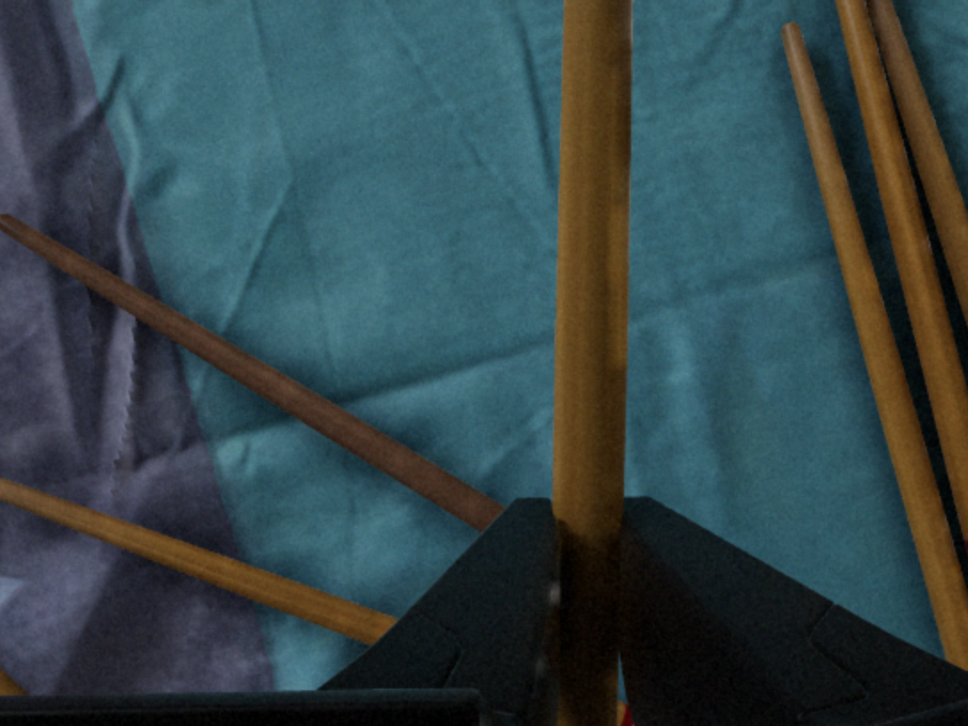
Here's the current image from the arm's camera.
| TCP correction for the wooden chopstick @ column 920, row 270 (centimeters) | right: 8, up: 0 |
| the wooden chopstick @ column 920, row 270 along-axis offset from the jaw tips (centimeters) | 11 |
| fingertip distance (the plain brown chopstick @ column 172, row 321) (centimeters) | 13 |
